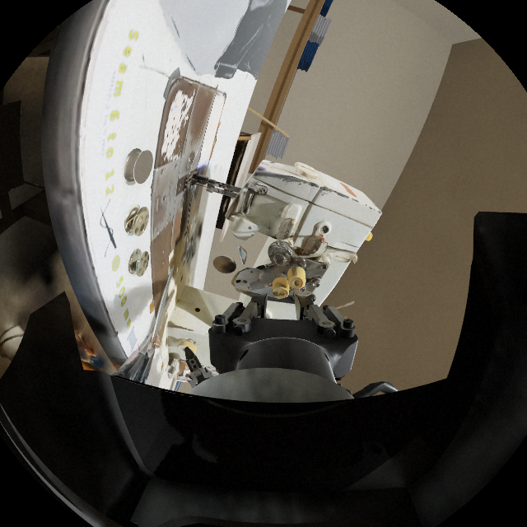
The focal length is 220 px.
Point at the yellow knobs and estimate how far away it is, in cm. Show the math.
Location: (292, 276)
Opposite edges: (296, 266), (296, 289)
Span in the image = 289 - 266 = 23 px
True span ≈ 2.5 cm
Depth = focal length × true span / span in the image = 220 × 2.5 / 23 = 23.9 cm
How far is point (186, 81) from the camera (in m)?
0.131
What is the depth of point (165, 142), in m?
0.153
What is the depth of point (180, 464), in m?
0.015
